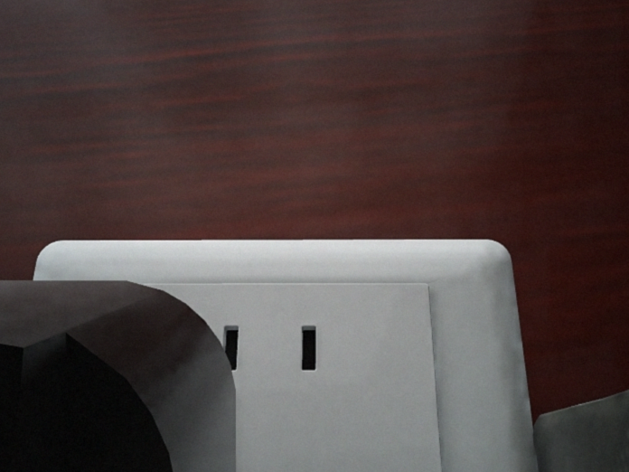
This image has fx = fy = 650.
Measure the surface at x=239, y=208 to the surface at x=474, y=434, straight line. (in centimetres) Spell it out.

twelve centimetres

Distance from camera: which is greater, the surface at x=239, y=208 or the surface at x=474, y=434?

the surface at x=239, y=208

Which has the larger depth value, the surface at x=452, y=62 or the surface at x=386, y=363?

the surface at x=452, y=62

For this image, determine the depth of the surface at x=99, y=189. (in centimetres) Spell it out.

twenty centimetres

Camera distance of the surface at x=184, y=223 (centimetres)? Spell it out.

twenty centimetres

